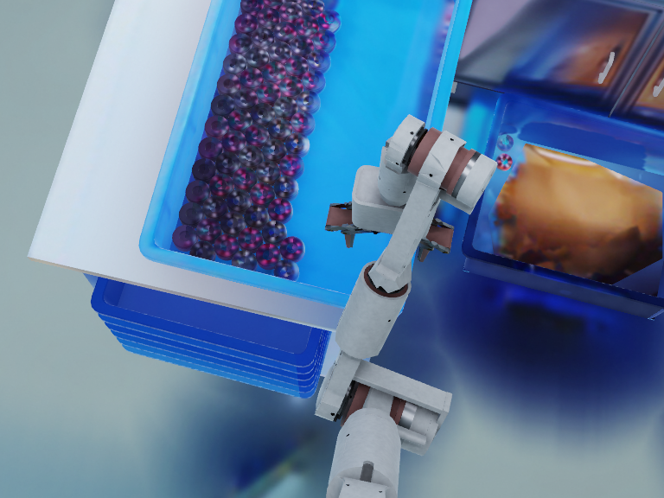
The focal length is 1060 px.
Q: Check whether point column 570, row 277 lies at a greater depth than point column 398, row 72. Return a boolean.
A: True
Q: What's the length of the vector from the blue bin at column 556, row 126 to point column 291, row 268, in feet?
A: 3.1
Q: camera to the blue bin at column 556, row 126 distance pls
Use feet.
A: 7.2
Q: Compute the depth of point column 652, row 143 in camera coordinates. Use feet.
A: 7.0
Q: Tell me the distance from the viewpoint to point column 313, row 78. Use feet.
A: 5.1
